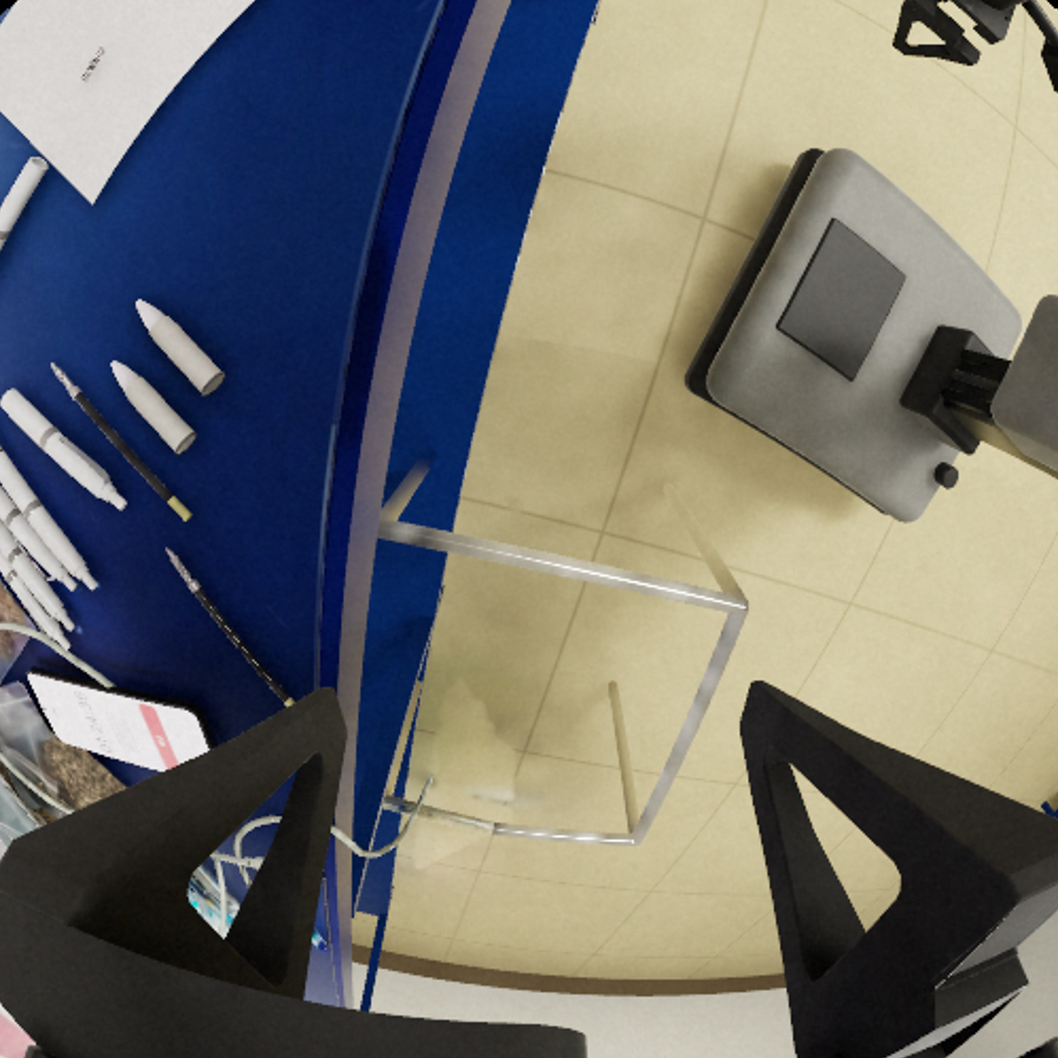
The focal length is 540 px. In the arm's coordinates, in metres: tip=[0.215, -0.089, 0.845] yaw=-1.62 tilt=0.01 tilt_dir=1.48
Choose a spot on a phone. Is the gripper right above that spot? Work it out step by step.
Phone: pixel (73, 704)
Going straight down, the gripper lands at: (541, 356)
Offset right in the picture ≈ -0.307 m
Offset up in the picture ≈ -0.106 m
Picture right, in the arm's axes = (cos(yaw), sin(yaw)) = (cos(-1.62), sin(-1.62)) = (-0.049, -0.999)
Picture up, in the arm's axes = (-sin(yaw), cos(yaw)) = (0.999, -0.049)
Move = offset right × picture right + offset up × picture up = -0.307 × (-0.049, -0.999) + (-0.106) × (0.999, -0.049) = (-0.091, 0.312) m
New position = tip + move = (0.215, -0.089) + (-0.091, 0.312) = (0.124, 0.223) m
Length of the move = √((-0.091)² + 0.312²) = 0.325 m
Lined up (within 0.02 m)? 0.325 ≥ 0.02, so no
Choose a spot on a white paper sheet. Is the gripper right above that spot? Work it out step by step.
White paper sheet: pixel (87, 177)
Going straight down, the gripper lands at: (541, 356)
Offset right in the picture ≈ -0.186 m
Offset up in the picture ≈ 0.174 m
Picture right, in the arm's axes = (cos(yaw), sin(yaw)) = (cos(-1.62), sin(-1.62)) = (-0.049, -0.999)
Picture up, in the arm's axes = (-sin(yaw), cos(yaw)) = (0.999, -0.049)
Move = offset right × picture right + offset up × picture up = -0.186 × (-0.049, -0.999) + 0.174 × (0.999, -0.049) = (0.183, 0.177) m
New position = tip + move = (0.215, -0.089) + (0.183, 0.177) = (0.398, 0.088) m
Length of the move = √(0.183² + 0.177²) = 0.255 m
Lined up (within 0.02 m)? 0.255 ≥ 0.02, so no
